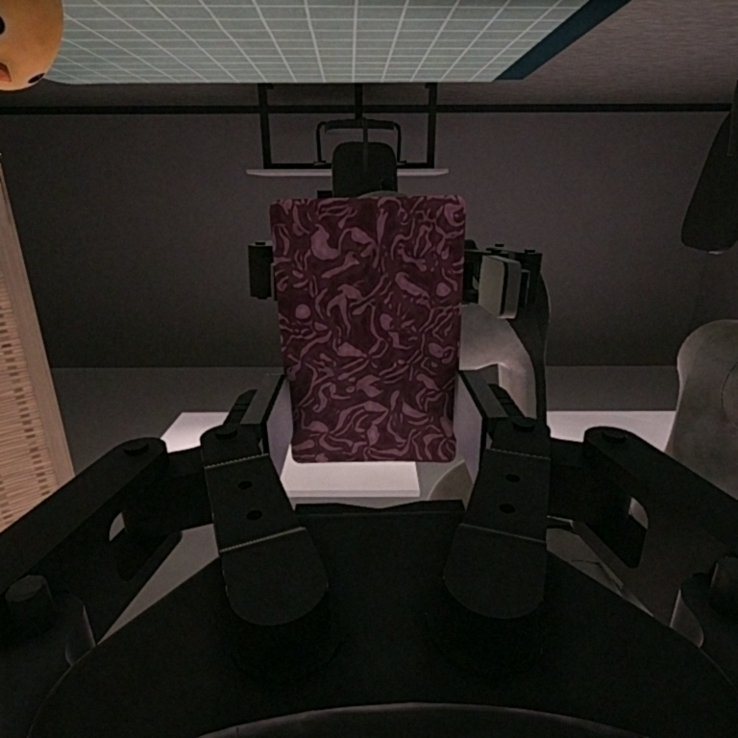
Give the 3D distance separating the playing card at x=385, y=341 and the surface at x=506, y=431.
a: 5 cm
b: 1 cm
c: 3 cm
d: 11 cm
a
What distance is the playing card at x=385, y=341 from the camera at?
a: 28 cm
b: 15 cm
b
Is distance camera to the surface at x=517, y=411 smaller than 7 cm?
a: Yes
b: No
b
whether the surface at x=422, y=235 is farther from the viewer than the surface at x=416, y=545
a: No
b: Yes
b
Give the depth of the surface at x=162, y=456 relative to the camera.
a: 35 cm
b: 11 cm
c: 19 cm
b
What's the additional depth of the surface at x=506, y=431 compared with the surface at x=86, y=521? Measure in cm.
3 cm.
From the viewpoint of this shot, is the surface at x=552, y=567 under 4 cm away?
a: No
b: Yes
a
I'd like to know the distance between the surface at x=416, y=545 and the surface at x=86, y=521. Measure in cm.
6 cm.
